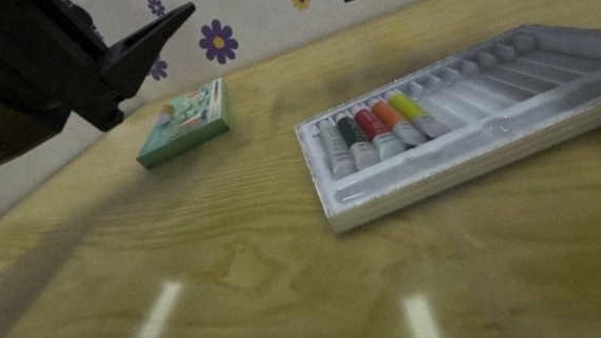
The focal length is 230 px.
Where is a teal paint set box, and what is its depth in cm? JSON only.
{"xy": [206, 105], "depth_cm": 29.2}
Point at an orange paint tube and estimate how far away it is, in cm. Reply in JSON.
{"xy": [403, 129], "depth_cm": 12.8}
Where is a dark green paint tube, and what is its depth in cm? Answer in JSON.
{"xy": [365, 160], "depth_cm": 12.5}
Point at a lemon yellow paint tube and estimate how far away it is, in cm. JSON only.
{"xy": [429, 128], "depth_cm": 12.5}
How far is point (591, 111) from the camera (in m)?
0.096
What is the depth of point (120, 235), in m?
0.177
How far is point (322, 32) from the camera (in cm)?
40.7
